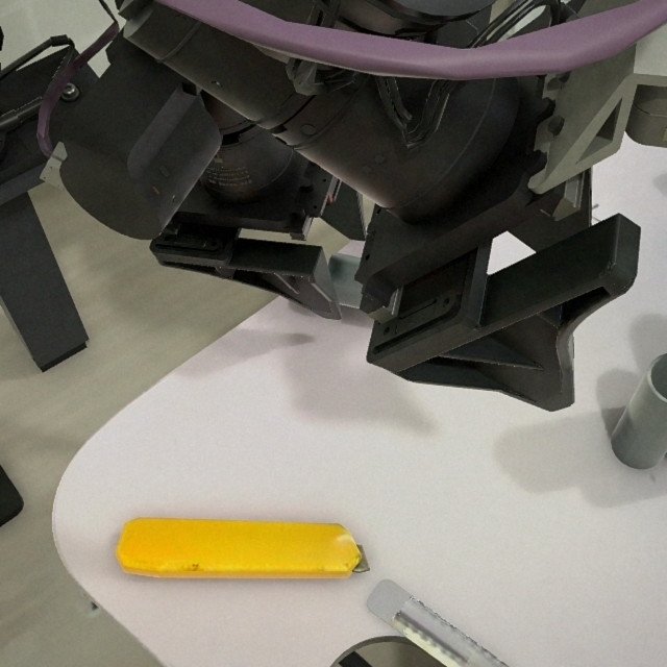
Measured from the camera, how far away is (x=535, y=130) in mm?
299

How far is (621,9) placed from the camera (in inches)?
7.26

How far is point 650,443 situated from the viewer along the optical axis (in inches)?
23.68

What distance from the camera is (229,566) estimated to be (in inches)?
23.19

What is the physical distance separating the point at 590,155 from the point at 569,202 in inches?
0.72

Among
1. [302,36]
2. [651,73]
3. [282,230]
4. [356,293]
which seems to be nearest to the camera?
[302,36]

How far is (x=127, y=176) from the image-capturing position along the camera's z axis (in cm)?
47.3

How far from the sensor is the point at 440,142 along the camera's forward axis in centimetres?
29.8

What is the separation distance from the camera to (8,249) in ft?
2.639

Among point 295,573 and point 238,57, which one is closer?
point 238,57

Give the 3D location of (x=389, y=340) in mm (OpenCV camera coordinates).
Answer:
(18, 2, 342)

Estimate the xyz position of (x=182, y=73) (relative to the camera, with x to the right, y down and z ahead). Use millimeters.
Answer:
(-42, -73, 293)

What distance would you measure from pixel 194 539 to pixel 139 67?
267 millimetres

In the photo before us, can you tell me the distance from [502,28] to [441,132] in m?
0.039

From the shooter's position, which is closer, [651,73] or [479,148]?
[651,73]

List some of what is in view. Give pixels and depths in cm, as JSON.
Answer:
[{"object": "yellow utility knife", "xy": [281, 544], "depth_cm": 59.5}, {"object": "long thin grey strip", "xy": [400, 608], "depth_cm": 59.0}]

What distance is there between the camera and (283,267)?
0.594 m

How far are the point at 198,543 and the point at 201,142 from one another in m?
0.232
